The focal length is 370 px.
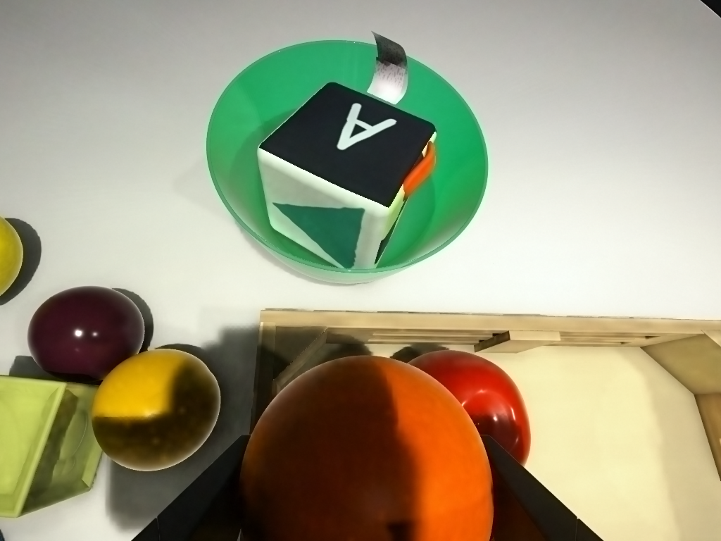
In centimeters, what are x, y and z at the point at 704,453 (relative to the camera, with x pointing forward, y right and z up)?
(24.5, 22.7, -12.0)

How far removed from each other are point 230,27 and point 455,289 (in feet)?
1.004

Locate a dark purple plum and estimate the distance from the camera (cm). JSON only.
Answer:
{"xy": [108, 337], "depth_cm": 19.3}

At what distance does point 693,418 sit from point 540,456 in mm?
117

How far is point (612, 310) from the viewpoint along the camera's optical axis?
0.280m

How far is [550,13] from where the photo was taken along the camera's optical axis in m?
0.397

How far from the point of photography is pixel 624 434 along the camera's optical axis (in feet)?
0.797

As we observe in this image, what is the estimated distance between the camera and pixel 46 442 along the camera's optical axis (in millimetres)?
164

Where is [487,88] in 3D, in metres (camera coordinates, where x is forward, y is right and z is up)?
(0.347, 0.119, 0.170)

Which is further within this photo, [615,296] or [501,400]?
[615,296]

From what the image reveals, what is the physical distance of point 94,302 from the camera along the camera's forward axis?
0.194 m

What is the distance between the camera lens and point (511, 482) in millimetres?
95

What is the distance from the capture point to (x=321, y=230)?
0.220m

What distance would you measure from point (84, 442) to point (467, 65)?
16.17 inches

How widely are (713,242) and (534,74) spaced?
21.7cm

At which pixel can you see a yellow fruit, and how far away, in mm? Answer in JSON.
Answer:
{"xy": [135, 432], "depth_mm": 166}

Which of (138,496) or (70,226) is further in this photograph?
(70,226)

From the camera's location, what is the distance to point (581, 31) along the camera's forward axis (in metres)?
0.393
